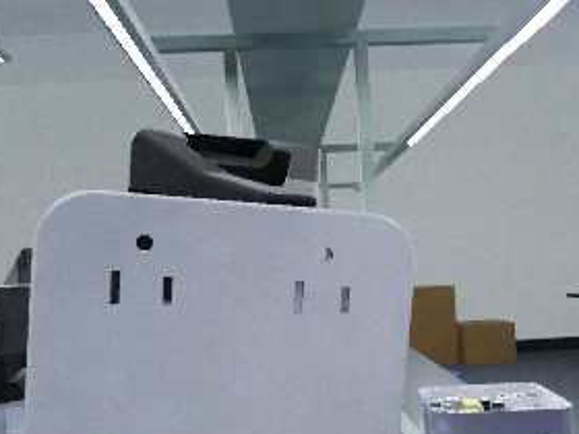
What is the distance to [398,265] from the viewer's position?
0.567ft

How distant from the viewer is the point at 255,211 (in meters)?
0.165

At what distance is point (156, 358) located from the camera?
16.1 centimetres

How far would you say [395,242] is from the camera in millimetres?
173

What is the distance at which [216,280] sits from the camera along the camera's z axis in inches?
6.44

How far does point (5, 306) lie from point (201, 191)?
99 mm

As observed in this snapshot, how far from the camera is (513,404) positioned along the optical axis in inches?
19.07

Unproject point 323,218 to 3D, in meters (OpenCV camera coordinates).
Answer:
(0.009, 0.001, 0.169)

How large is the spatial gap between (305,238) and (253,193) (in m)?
0.020

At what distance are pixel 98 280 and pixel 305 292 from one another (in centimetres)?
5.0

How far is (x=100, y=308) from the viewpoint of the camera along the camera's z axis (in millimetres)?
158

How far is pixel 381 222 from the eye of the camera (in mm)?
172

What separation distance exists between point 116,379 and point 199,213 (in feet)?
0.144

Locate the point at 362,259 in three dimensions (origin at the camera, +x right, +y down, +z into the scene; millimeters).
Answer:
(19, 11, 171)
